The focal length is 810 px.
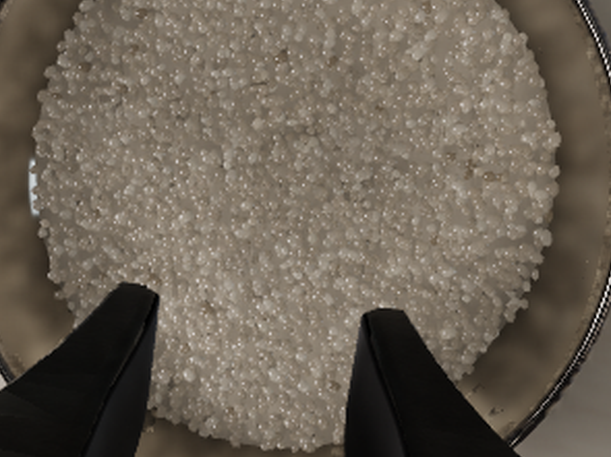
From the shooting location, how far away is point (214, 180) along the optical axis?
190 mm

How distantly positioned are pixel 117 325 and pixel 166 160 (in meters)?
0.089

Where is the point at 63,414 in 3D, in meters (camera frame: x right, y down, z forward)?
(-0.026, 0.020, 0.086)

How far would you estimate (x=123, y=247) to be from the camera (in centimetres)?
19.3

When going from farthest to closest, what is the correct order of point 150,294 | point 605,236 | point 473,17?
point 473,17 > point 605,236 > point 150,294

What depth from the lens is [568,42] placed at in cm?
15.9

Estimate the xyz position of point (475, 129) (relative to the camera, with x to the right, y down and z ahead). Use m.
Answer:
(0.037, -0.022, 0.181)

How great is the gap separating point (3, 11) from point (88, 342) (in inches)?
3.98

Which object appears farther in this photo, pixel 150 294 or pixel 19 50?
pixel 19 50

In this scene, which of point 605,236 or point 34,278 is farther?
point 34,278

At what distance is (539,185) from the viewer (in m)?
0.180

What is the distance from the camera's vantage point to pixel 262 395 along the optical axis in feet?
0.621

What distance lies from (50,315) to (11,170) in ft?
0.119

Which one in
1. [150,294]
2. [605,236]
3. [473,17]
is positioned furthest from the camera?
[473,17]

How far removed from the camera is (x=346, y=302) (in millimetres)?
190

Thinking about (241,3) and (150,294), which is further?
(241,3)

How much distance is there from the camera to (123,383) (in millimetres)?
101

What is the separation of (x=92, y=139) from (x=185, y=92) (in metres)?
0.026

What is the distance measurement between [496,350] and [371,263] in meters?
0.033

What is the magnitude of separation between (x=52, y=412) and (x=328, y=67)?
11.7 cm

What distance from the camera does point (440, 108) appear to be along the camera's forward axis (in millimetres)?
181

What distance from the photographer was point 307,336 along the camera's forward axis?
19.0 cm

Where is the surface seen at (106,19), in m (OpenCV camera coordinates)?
(-0.047, -0.049, 0.188)
